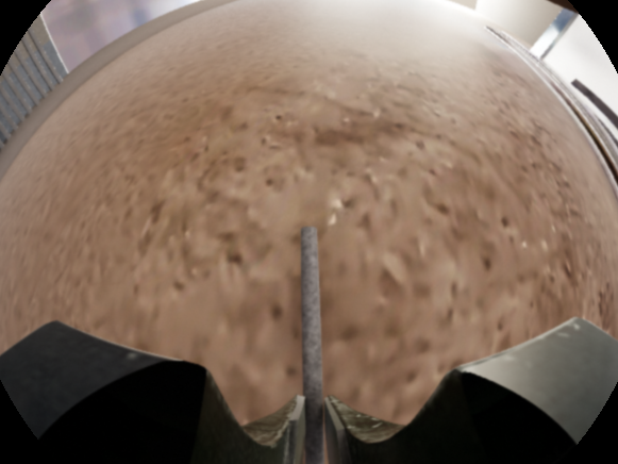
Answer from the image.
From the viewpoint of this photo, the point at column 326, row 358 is 133 mm away.
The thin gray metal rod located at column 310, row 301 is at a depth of 121 mm.
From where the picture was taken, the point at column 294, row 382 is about 126 mm away.
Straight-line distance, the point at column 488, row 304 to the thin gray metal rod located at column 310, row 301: 141 mm.
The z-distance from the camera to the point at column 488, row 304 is 141 mm.
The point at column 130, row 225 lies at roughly 183 mm from the camera.
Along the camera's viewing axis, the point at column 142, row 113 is 283 mm out.
